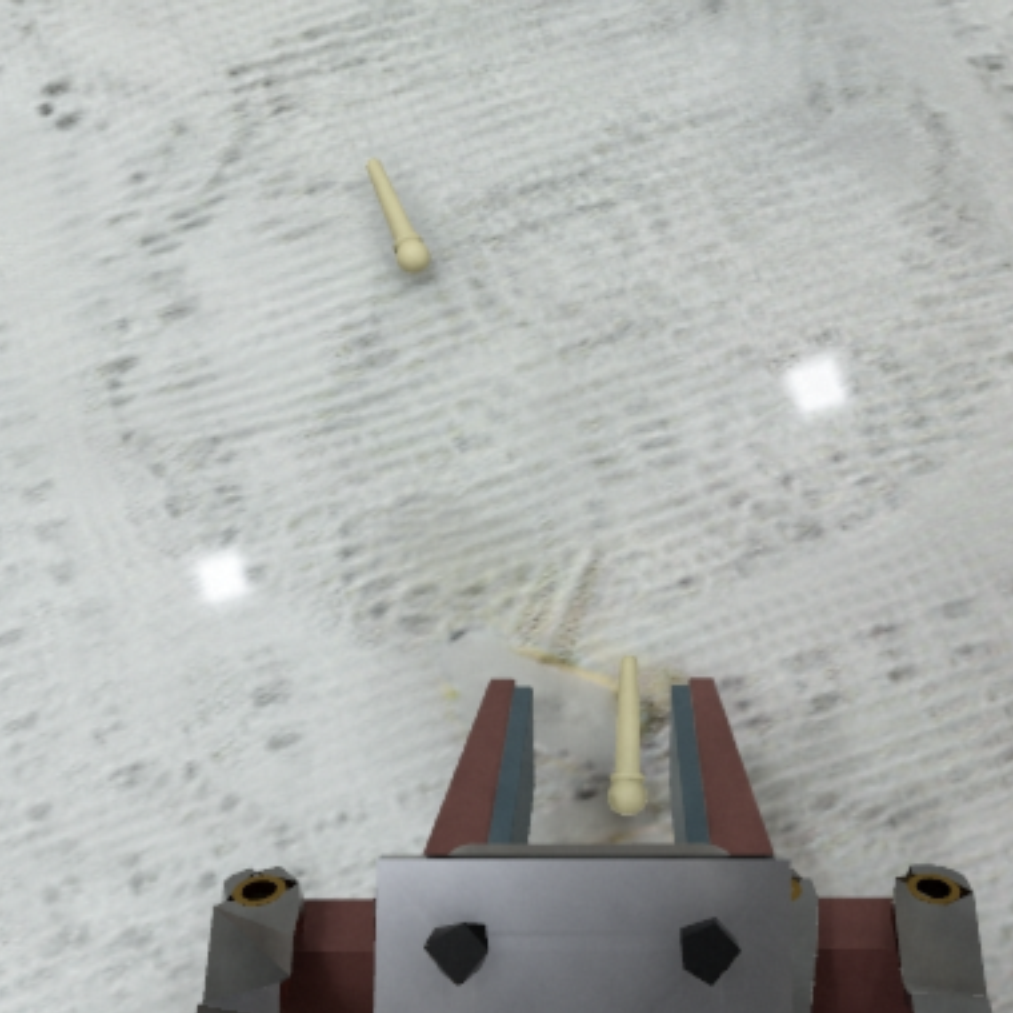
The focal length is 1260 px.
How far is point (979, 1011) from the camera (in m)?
0.127
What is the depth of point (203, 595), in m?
0.251
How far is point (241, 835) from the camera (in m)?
0.238
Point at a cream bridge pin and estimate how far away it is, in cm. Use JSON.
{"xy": [625, 787], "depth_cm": 23.3}
